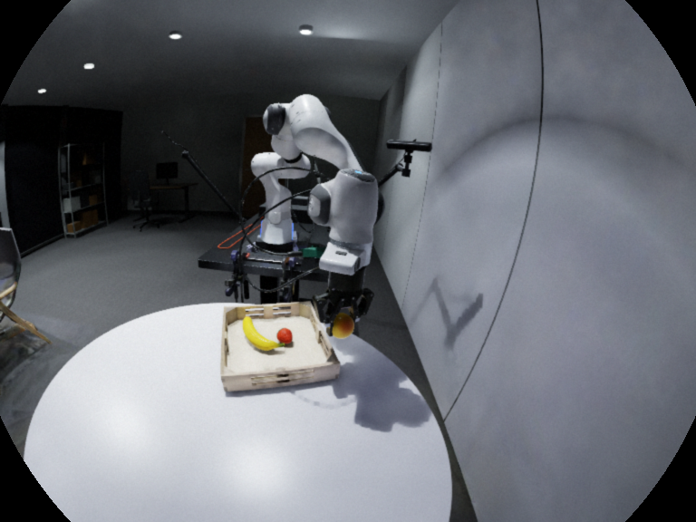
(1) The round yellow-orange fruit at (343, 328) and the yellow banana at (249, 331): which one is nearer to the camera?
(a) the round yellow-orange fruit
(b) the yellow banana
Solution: a
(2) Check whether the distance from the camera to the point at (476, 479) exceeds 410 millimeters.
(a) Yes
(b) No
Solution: a
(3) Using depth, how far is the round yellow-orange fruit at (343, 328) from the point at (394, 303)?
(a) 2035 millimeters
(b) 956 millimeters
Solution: a
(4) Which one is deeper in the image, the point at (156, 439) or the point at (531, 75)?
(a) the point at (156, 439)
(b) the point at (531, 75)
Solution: b
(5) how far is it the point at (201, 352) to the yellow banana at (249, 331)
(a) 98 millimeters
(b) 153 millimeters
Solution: b
